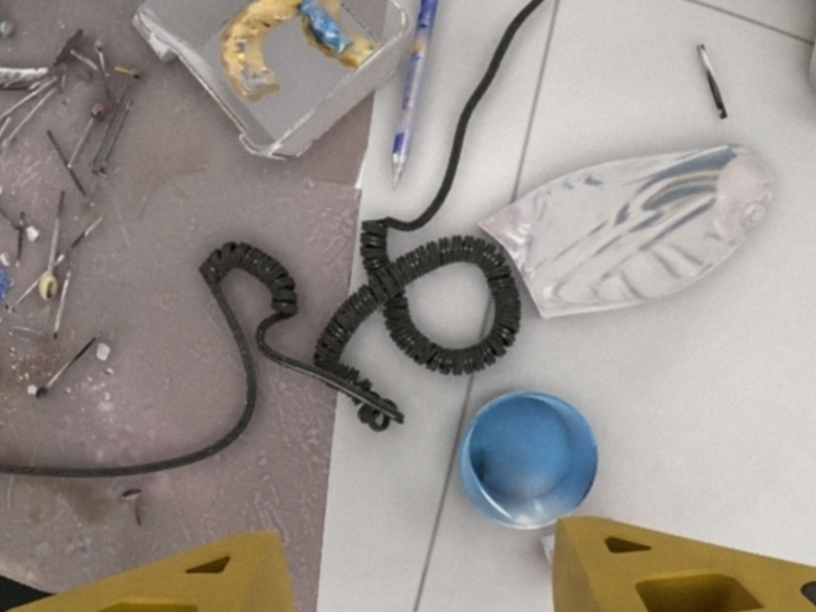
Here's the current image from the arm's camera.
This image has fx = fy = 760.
[INFO] Euclidean distance the black coiled cord near (356, 310) to the crumpled plastic bag near (601, 212): 0.12m
[INFO] spatial distance the blue plastic cup near (528, 474) to the pen near (420, 46): 0.21m
[INFO] the crumpled plastic bag near (601, 212) measured width: 0.07m
[INFO] the blue plastic cup near (528, 474) width estimate: 0.06m
[INFO] depth to the pen near (420, 46): 0.34m
[INFO] the black coiled cord near (356, 310) z-depth: 0.33m
